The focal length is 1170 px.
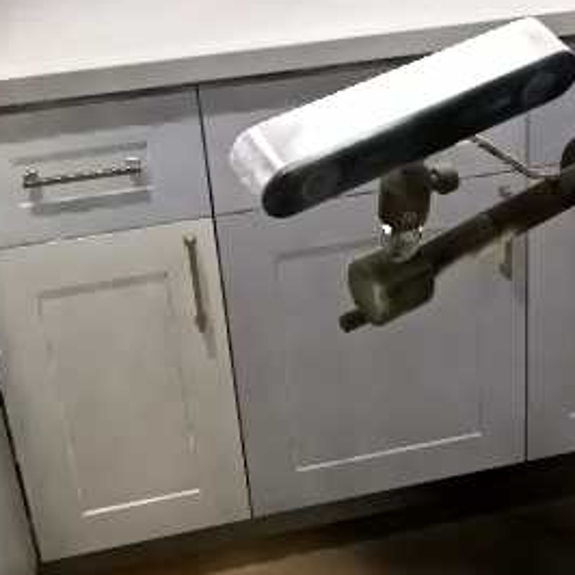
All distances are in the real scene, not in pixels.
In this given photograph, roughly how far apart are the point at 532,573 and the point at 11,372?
35.18 inches

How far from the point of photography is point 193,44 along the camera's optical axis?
1531mm

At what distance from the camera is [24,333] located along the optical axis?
1698 mm

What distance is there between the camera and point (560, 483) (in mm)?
2121

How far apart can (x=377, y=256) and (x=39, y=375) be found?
3.939ft

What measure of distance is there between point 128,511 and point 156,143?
61.9cm

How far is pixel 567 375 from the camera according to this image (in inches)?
74.72

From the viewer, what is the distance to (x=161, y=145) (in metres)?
1.58

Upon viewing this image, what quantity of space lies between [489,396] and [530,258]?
0.841 ft

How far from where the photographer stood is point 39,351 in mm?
1717

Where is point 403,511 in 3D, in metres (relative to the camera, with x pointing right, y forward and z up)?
(0.208, 2.108, -0.393)

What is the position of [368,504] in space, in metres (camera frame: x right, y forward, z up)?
(0.146, 2.099, -0.378)

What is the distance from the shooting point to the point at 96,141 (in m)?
1.57

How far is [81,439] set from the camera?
5.943 feet

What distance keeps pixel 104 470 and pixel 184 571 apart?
0.988 ft

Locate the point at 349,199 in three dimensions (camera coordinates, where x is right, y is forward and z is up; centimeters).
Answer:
(8.9, 167.0, 12.6)

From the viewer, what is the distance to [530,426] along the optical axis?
76.40 inches

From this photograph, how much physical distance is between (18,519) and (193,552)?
1.243 ft
